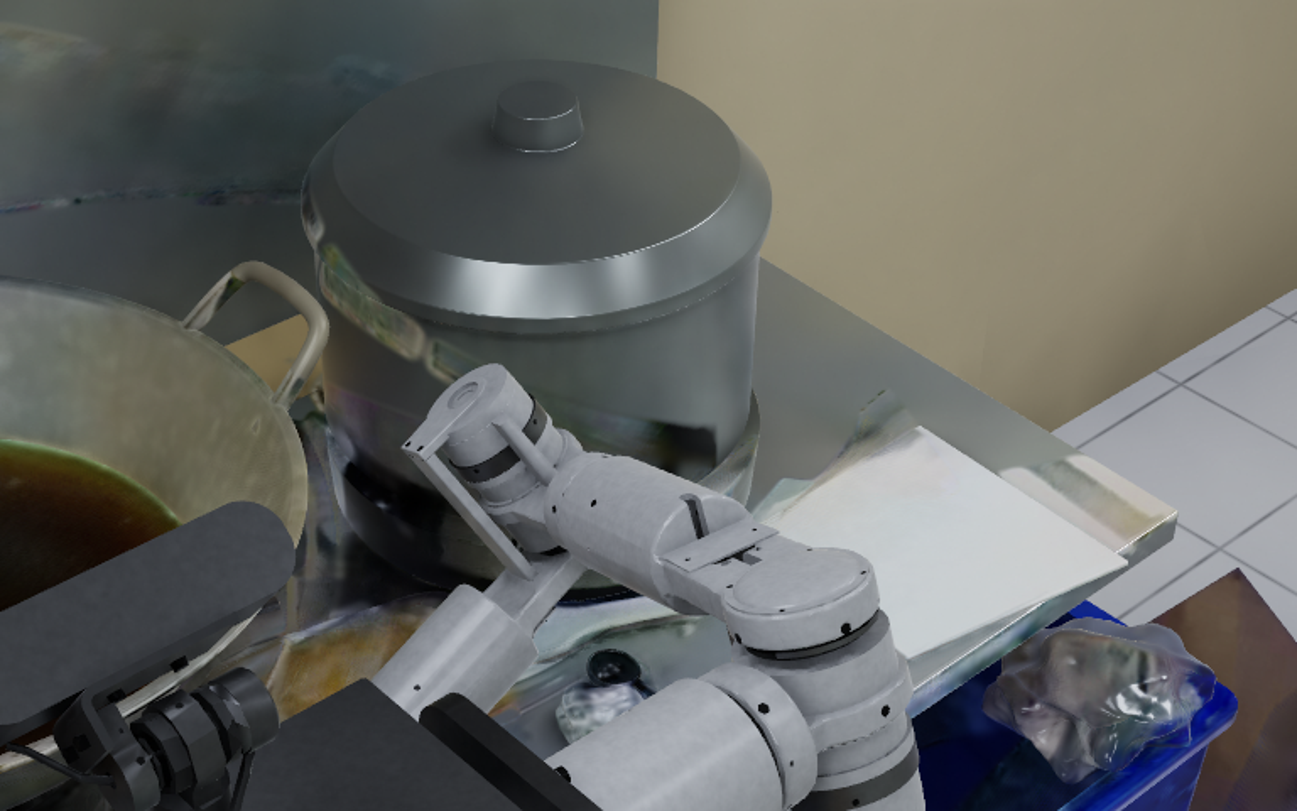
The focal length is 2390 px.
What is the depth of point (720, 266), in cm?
202.5
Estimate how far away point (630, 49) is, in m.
2.710
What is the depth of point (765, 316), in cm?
253.4
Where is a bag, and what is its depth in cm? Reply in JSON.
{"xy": [1091, 723], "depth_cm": 254.5}
